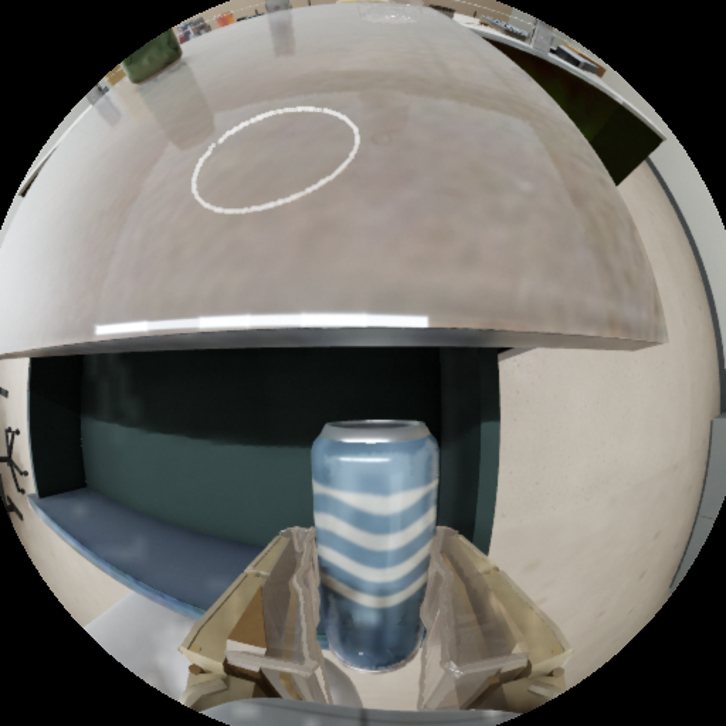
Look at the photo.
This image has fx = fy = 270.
depth at the drink can at <392, 485>: 8 centimeters
larger camera distance point <153, 196> or point <505, 628>: point <153, 196>
camera-to-point <536, 186> distance: 6 centimeters
point <122, 431> depth from viewpoint: 23 centimeters
point <112, 487> range from camera: 22 centimeters
range to point <474, 142>: 6 centimeters
viewer distance to point <379, 108>: 6 centimeters
true distance point <536, 186> to the drink can at <392, 485>: 11 centimeters
